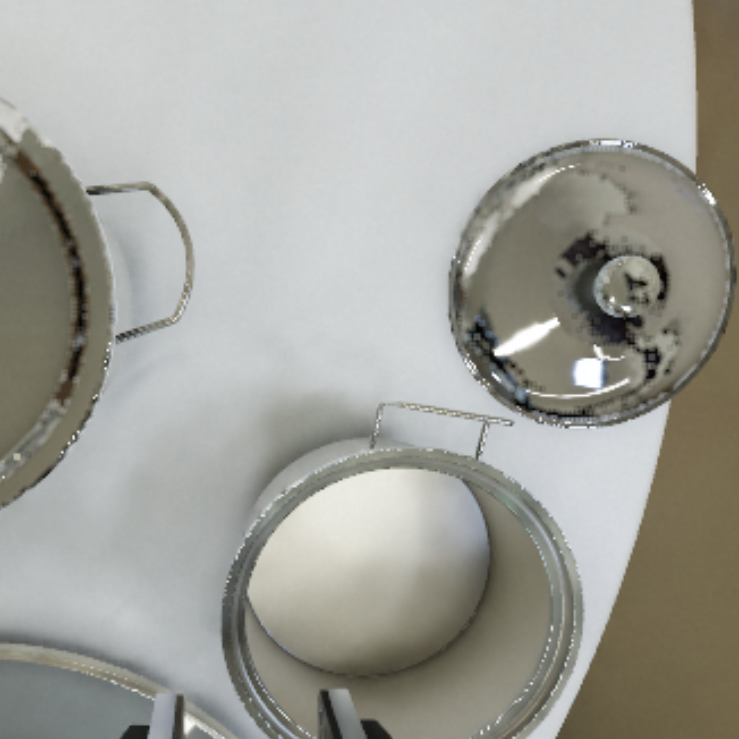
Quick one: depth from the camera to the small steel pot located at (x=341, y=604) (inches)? 7.6 in
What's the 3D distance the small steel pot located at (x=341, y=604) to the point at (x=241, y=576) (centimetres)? 5.7 cm
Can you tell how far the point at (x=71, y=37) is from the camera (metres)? 0.148 m
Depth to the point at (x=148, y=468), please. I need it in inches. 6.7 in
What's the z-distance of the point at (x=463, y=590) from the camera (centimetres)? 20.6 cm
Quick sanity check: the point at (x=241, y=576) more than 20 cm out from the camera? no
